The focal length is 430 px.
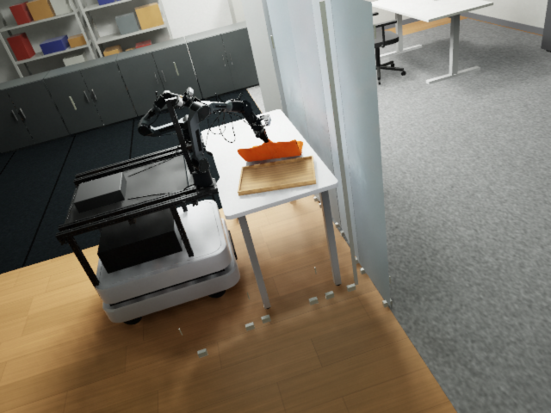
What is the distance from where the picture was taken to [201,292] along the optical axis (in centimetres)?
264.9

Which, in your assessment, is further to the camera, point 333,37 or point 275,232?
point 275,232

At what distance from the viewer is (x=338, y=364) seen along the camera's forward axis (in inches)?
86.28

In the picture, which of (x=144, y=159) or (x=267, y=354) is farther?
(x=144, y=159)

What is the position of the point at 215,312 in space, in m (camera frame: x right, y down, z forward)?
(-0.366, 0.650, 2.648)

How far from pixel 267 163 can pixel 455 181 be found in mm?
1640

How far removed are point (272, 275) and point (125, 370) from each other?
1025 mm

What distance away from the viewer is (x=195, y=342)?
2.489m

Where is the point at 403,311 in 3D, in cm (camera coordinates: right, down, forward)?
(70.4, 57.6, 238.3)

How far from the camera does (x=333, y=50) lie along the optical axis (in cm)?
203.9

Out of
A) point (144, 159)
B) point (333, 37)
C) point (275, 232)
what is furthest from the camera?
point (275, 232)

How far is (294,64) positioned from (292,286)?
1434mm

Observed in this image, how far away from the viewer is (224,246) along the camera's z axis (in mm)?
2600

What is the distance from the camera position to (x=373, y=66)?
5.489 feet

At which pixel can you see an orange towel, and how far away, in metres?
(274,150), 2.424 metres

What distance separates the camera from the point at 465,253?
8.704 feet

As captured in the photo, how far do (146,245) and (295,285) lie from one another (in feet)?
3.076

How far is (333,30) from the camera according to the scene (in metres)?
1.951
